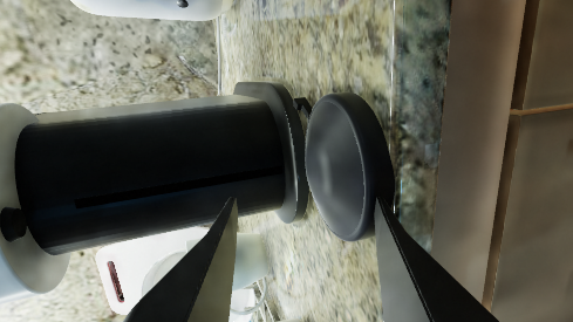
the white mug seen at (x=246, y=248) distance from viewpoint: 501 millimetres.
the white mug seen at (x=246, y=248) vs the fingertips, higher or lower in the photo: Lower.
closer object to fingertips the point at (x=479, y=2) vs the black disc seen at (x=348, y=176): The black disc.
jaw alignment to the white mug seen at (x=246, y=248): 85 millimetres to the left and 251 millimetres down.
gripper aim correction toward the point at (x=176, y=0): 150 millimetres to the left and 74 millimetres up.
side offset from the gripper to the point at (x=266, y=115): 32 millimetres to the left.
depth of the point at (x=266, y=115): 285 millimetres.
